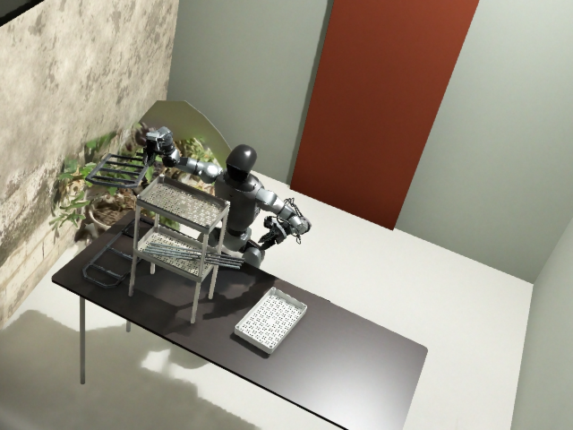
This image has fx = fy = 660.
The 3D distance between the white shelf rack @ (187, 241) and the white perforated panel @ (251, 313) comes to forty-one centimetres.
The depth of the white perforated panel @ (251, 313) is two hundred seventy-nine centimetres.
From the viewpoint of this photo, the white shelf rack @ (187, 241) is two hundred seventy-one centimetres away.
